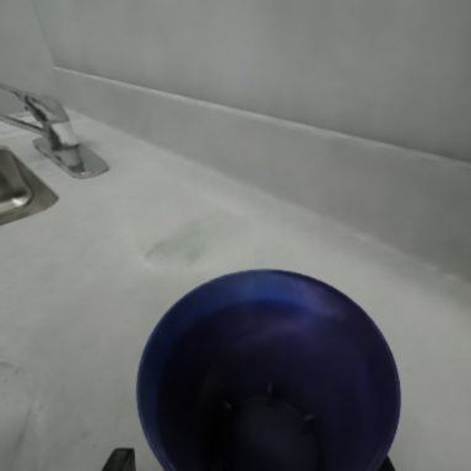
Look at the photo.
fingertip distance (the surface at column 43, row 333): 19.6 centimeters
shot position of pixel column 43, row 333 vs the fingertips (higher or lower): higher
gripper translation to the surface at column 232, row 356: left 0.8 centimeters; up 2.7 centimeters; forward 1.9 centimeters
